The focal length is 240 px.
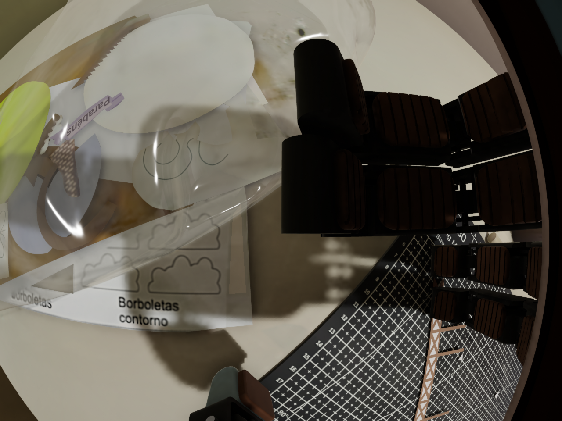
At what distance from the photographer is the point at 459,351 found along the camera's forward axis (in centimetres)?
12.2

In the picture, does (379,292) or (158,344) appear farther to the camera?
(379,292)

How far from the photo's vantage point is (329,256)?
133 mm

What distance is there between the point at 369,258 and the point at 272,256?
58 millimetres

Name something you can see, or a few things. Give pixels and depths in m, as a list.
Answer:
- printed white sheet [203, 268]: 0.119 m
- brown lattice strip [436, 327]: 0.127 m

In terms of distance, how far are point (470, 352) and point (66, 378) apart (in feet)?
0.96

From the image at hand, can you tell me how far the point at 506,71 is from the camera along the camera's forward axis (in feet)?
0.90

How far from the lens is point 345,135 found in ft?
0.18

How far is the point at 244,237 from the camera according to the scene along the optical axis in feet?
0.41

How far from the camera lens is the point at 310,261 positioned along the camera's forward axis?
131 mm

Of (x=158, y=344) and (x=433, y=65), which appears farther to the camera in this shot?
(x=433, y=65)

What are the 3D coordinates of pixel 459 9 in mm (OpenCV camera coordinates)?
(343, -387, 258)

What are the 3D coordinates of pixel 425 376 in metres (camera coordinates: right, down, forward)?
(0.098, 0.113, 0.117)

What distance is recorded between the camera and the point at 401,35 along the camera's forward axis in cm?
21.8

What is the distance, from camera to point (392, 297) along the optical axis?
0.427ft

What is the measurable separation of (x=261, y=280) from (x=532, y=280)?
0.409 ft

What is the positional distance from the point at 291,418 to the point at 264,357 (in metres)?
0.04

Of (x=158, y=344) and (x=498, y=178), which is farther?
(x=158, y=344)
